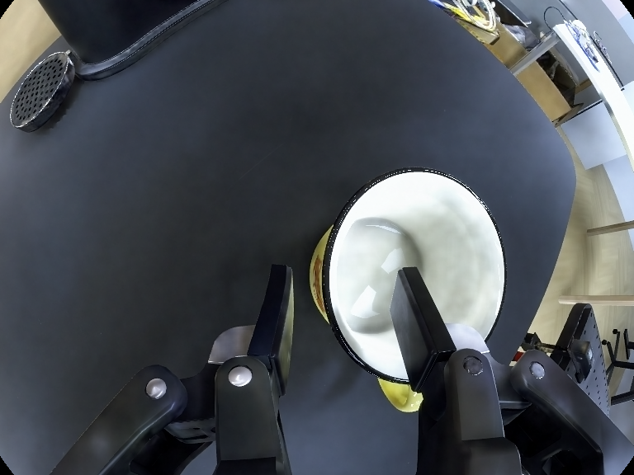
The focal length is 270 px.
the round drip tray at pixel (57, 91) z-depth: 13.1 centimetres
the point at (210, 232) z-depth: 17.4 centimetres
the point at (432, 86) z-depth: 22.4 centimetres
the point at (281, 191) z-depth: 18.5 centimetres
